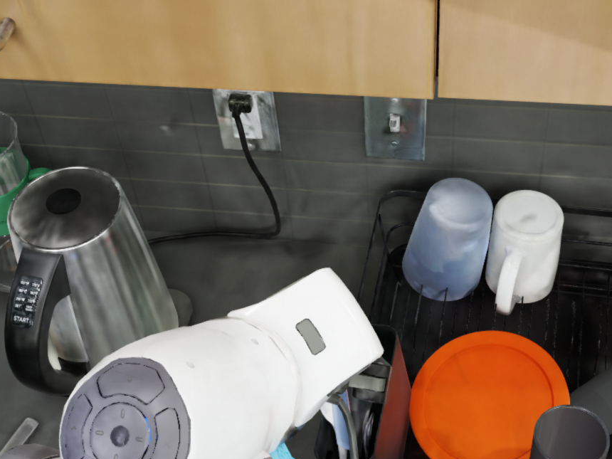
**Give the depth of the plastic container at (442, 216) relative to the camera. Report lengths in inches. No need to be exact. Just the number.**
42

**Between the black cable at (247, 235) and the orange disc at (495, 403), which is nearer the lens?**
orange disc

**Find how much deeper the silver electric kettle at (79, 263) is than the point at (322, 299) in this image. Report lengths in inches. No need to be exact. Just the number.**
15

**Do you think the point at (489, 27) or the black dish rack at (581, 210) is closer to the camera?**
point at (489, 27)

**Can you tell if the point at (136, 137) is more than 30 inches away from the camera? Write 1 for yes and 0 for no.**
1

